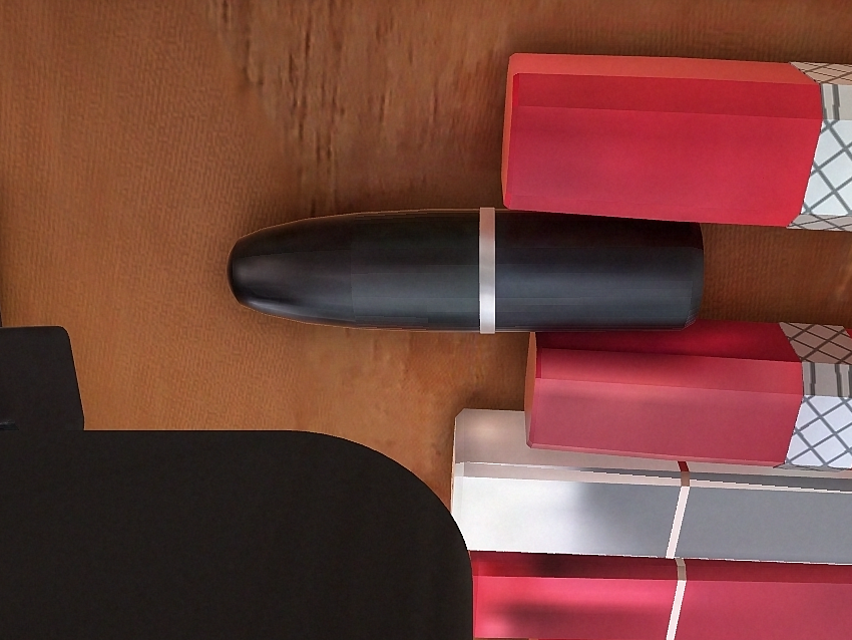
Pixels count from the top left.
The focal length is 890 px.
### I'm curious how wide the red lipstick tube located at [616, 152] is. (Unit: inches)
1 inch

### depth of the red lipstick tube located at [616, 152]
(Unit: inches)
5 inches

